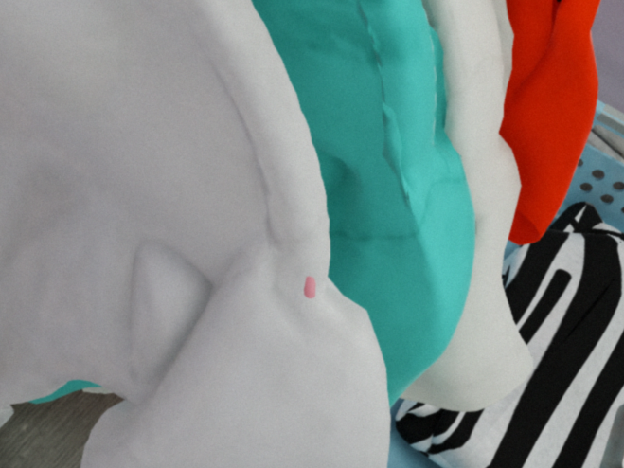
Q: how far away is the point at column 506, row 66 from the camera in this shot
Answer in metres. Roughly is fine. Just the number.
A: 0.66
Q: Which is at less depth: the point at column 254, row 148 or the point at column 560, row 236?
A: point at column 254, row 148
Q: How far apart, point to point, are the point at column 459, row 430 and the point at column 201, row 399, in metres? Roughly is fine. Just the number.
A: 0.39
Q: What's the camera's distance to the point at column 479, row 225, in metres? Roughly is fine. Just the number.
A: 0.69
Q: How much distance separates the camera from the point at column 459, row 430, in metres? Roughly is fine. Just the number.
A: 1.00
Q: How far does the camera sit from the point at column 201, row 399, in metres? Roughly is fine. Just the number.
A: 0.63
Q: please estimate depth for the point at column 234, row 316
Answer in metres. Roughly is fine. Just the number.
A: 0.62
